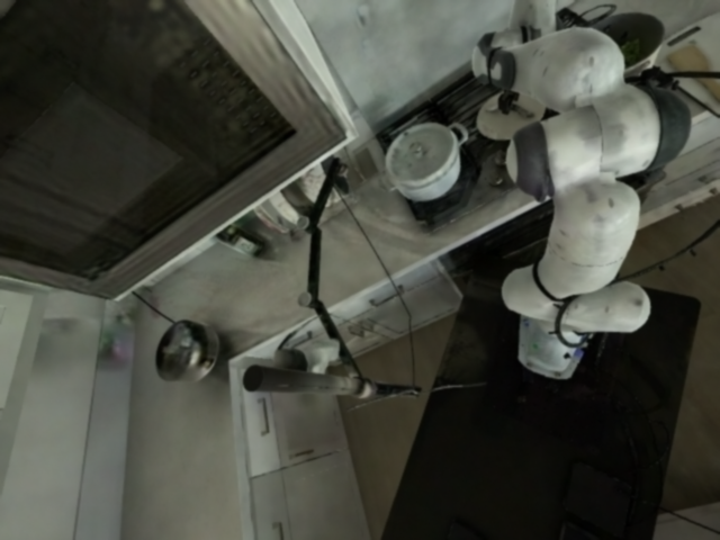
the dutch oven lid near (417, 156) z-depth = 38 inches
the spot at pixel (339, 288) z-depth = 45 inches
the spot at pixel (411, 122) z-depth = 49 inches
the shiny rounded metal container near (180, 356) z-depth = 47 inches
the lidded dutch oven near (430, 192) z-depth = 39 inches
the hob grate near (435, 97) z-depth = 47 inches
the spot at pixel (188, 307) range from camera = 60 inches
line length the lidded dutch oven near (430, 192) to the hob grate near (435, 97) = 19 inches
